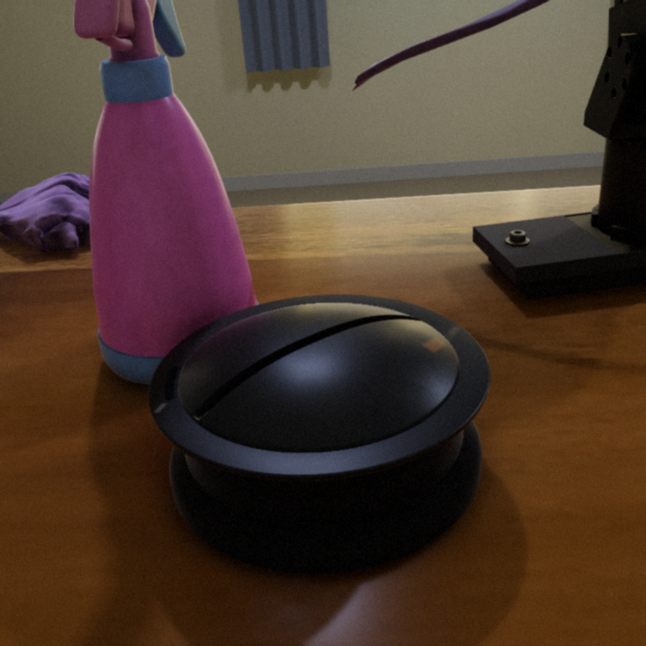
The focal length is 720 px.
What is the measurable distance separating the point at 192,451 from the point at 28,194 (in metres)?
0.447

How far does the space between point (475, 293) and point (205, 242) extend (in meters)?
0.181

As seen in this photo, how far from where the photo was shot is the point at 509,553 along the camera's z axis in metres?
0.256

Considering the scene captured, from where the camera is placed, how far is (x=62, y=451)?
1.080 feet

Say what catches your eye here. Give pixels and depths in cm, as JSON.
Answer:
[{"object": "pink spray bottle", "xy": [195, 246], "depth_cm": 34.8}]

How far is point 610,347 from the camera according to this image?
1.237 feet

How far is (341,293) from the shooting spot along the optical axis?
0.460 metres

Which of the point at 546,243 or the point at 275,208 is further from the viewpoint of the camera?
the point at 275,208

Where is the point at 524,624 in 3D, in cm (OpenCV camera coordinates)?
(6.5, 9.7, 23.0)

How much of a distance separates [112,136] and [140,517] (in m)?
0.173

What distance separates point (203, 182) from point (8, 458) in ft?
0.517

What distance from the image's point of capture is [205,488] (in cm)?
27.0

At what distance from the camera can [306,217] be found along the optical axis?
595 millimetres

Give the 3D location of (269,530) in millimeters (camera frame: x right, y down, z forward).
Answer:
(-19, 74, 254)

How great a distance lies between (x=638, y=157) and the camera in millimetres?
417

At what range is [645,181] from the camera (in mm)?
421

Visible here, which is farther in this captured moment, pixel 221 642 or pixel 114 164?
pixel 114 164
